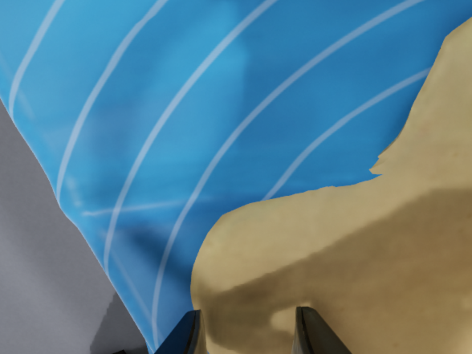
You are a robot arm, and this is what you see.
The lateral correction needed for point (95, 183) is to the left.
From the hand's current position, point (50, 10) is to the left.
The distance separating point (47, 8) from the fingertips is 3 inches.
